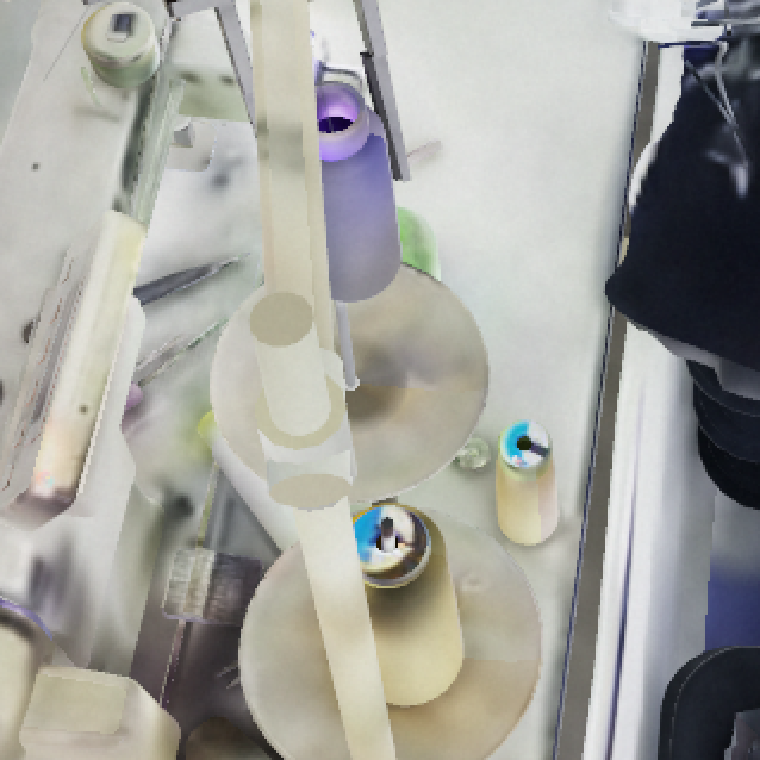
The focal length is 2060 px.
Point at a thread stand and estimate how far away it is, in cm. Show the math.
Position in the image: (306, 625)
Opposite edges: (219, 341), (471, 313)
Apparent span = sqrt((471 - 219)^2 + (341 - 313)^2) = 254 px
Physical span ≈ 12.3 cm
Distance = focal length * physical span / apparent span = 2060 * 12.3 / 254 = 99.8 cm
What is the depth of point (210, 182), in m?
1.387
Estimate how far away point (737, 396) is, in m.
1.354
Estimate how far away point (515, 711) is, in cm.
88.6
